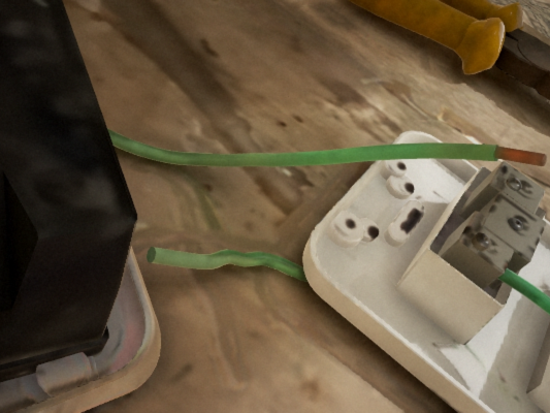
**Between the spot at pixel (309, 395) and the spot at pixel (99, 69), which is nearer the lens? Use a full sentence.**
Weighing the spot at pixel (99, 69) against the spot at pixel (309, 395) for camera distance, the nearer is the spot at pixel (309, 395).

**Between the green wire @ (297, 274) and the spot at pixel (26, 254), which is nearer the lens? Use a full sentence.**
Weighing the spot at pixel (26, 254) against the green wire @ (297, 274) for camera distance, the nearer is the spot at pixel (26, 254).

**Between the spot at pixel (193, 67) and the spot at pixel (258, 230), which is nearer the lens? Use a full sentence.**
Weighing the spot at pixel (258, 230) against the spot at pixel (193, 67) for camera distance, the nearer is the spot at pixel (258, 230).

